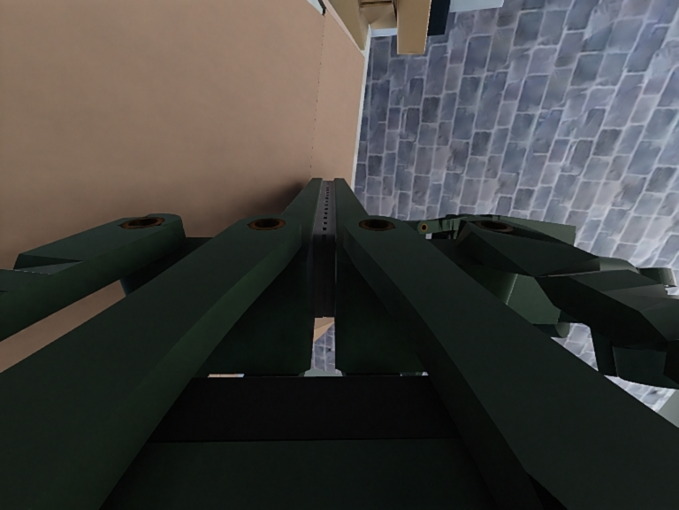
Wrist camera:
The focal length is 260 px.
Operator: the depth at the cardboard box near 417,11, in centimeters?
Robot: 31.6 centimeters.
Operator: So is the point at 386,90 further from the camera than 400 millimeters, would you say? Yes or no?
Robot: Yes.
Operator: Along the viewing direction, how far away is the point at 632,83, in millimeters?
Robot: 739 millimeters.
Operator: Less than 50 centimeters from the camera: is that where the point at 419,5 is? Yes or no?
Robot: Yes.
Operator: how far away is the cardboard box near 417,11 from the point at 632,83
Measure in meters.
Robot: 0.862 meters.
